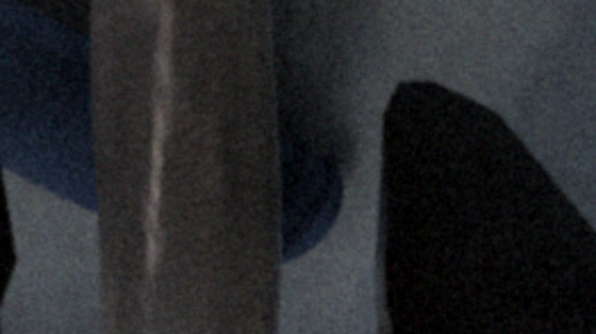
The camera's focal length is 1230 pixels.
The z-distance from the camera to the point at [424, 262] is 3.9 inches.
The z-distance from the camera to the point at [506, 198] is 4.3 inches.
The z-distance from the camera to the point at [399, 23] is 6.6 inches.
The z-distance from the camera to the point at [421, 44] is 6.7 inches.
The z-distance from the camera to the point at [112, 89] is 4.8 inches.
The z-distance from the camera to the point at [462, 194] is 4.3 inches.
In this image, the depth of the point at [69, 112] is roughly 5.9 inches.
